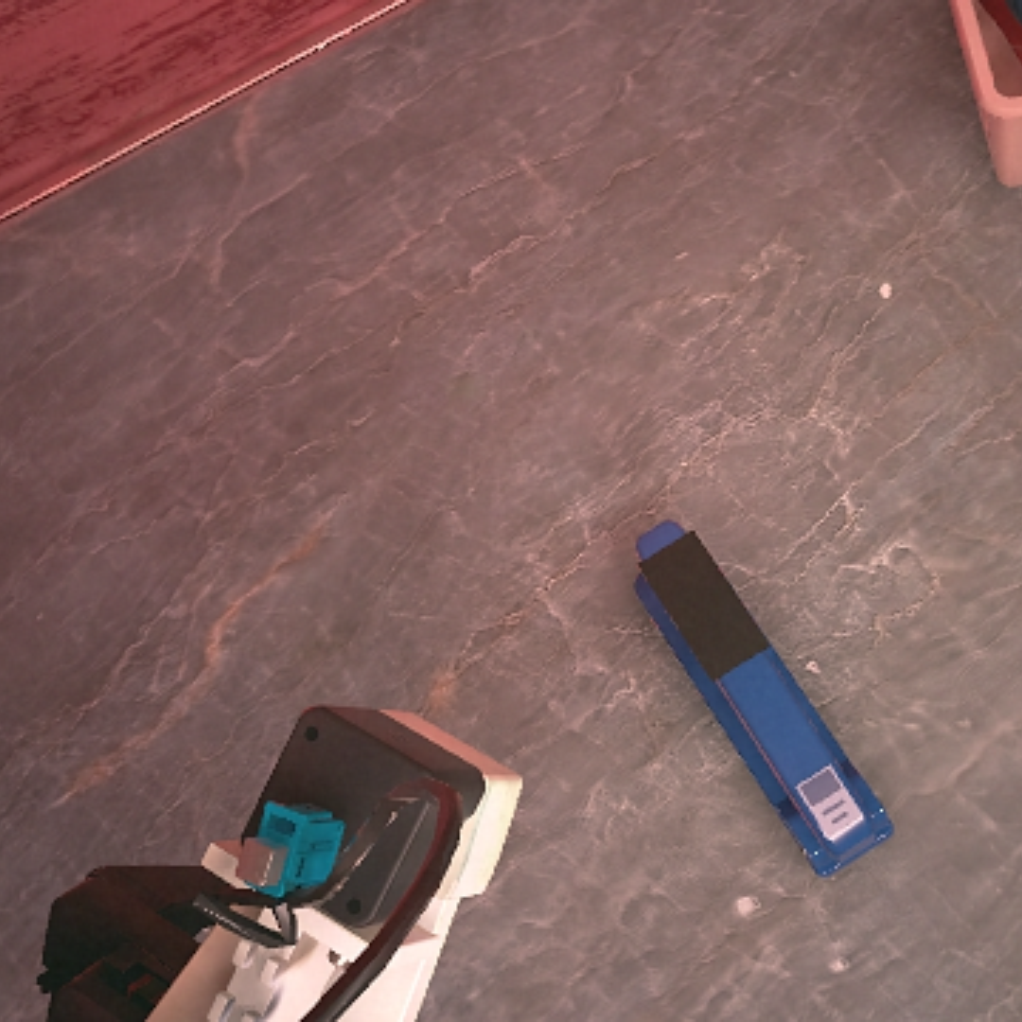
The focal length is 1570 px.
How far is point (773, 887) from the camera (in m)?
0.639
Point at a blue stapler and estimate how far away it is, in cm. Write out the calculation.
Location: (799, 762)
Endpoints: (650, 530), (860, 857)
Span in pixels = sqrt((860 - 650)^2 + (857 - 530)^2) = 389 px
Actual span: about 15.4 cm
Depth = focal length * actual span / span in pixels = 1570 * 15.4 / 389 = 62.2 cm
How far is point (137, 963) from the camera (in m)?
0.327
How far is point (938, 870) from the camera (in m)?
0.630
